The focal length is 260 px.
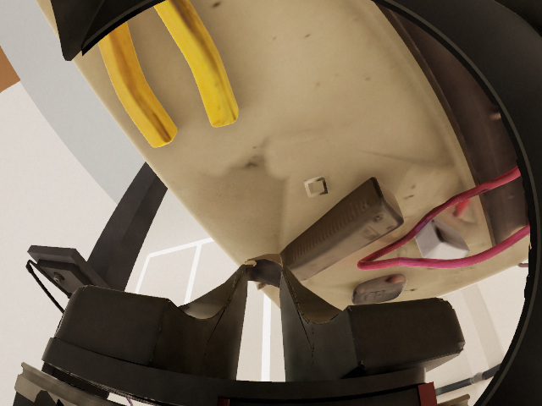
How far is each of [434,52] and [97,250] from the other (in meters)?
0.450

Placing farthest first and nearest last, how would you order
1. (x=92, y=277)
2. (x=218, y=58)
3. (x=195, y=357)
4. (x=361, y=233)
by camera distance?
(x=92, y=277), (x=361, y=233), (x=218, y=58), (x=195, y=357)

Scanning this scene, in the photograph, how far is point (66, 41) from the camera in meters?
0.010

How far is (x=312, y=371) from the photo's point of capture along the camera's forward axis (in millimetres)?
53

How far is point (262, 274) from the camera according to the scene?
146mm

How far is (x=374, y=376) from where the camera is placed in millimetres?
27

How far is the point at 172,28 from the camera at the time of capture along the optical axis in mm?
86

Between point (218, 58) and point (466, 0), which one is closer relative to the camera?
point (466, 0)

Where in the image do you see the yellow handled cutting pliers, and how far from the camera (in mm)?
(194,41), 91 mm

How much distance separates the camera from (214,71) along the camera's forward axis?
103mm

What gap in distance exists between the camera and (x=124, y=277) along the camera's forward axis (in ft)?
1.145

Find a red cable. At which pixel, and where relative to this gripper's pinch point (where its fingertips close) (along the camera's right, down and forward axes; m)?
(489, 186), offset (0.148, -0.044, -0.012)

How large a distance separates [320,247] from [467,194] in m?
0.114

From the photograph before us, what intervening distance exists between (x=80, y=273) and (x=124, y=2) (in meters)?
0.323

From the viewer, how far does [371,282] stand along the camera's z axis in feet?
0.768

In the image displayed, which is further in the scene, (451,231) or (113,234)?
(113,234)

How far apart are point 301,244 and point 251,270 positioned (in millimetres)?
52

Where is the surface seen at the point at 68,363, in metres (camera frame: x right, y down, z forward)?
(-0.029, 0.023, 0.025)

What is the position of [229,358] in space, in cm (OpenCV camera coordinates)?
(-1.6, 6.0, 8.8)
